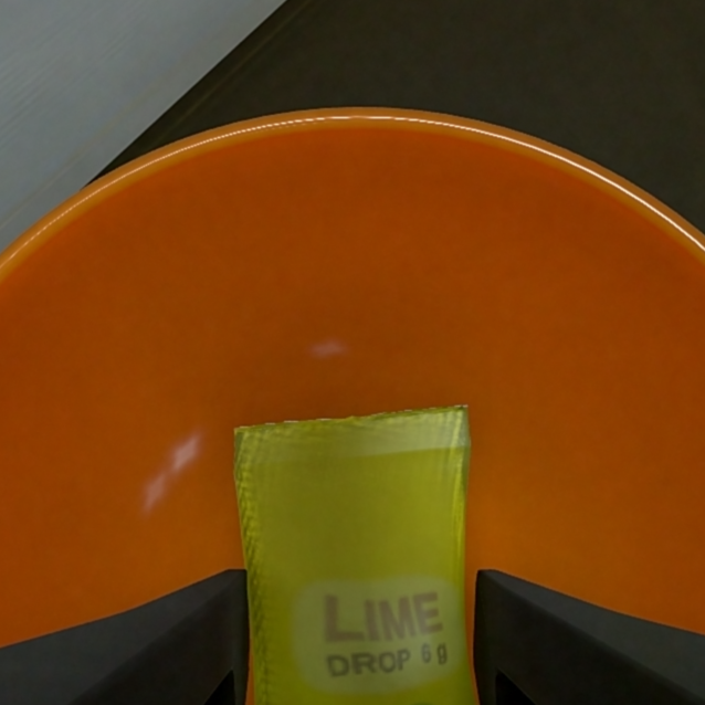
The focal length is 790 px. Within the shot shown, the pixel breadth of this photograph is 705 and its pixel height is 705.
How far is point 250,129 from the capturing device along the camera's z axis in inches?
3.89

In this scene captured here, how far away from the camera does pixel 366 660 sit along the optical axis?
99mm

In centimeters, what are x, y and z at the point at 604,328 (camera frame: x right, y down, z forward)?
(3.7, -0.3, 11.5)

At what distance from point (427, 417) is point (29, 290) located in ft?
0.185

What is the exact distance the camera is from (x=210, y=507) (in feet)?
0.437

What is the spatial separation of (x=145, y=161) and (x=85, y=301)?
0.024 metres

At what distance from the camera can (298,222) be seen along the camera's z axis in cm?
11.7

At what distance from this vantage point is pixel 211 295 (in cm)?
12.3

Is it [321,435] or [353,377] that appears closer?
[321,435]

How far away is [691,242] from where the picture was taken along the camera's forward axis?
0.095 metres

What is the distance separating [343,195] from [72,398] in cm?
5.0

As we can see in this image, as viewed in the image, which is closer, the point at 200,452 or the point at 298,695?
the point at 298,695

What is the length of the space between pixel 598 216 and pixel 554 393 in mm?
34

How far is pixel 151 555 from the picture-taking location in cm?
12.8

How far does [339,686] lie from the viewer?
9.8 cm

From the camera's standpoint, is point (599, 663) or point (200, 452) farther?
point (200, 452)

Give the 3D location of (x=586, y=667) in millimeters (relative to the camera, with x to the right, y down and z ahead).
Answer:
(19, 25, 63)

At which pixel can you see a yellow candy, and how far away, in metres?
(388,481), 0.109 metres
